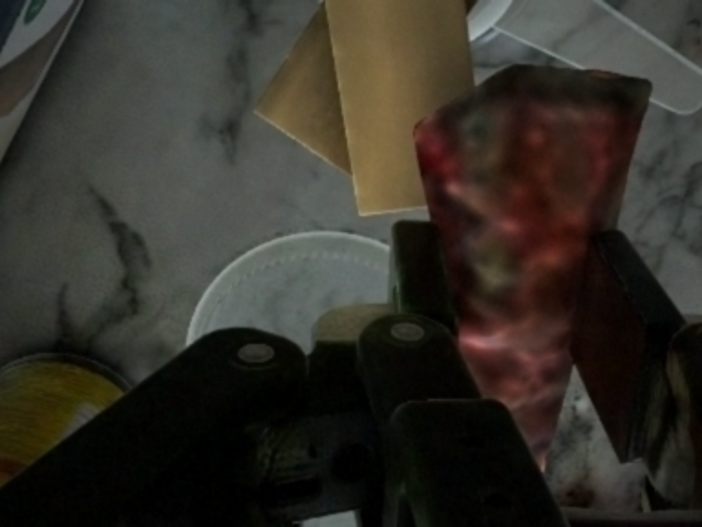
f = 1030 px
### camera-to-spot at pixel (x=158, y=86) minus camera-to-spot at pixel (x=238, y=456) (mm)? Answer in JSON.
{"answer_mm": 276}

### What's the depth to the spot at pixel (x=361, y=493) (mm)? Answer in JSON.
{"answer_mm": 126}

### Figure out the depth difference between the spot at pixel (x=0, y=231) and the closer spot at pixel (x=189, y=370)
In mm, please. Answer in JSON.
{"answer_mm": 306}

### What's the camera depth reading for the spot at pixel (x=465, y=194) (mm)? Answer in JSON.
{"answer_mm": 157}

### For this image, determine the depth of the spot at pixel (x=44, y=480). In mm, please. Answer in JSON.
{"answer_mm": 95}

